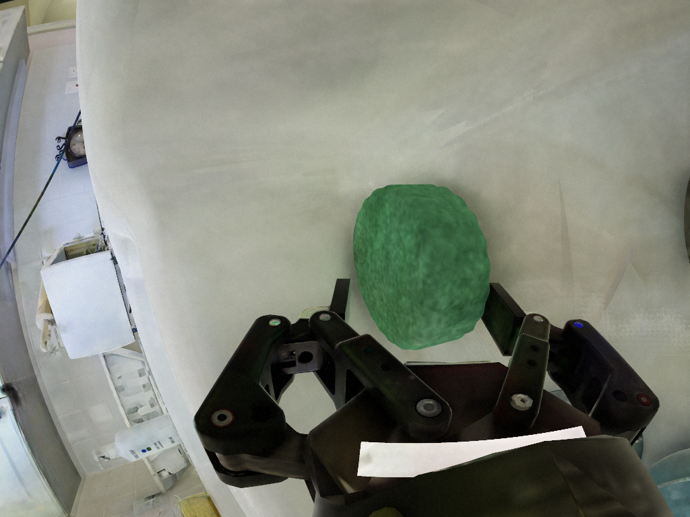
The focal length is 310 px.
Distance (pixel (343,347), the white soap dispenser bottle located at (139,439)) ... 0.608 metres.
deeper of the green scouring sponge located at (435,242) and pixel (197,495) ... Pixel (197,495).
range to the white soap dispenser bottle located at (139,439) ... 0.432 metres.
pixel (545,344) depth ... 0.087 metres.
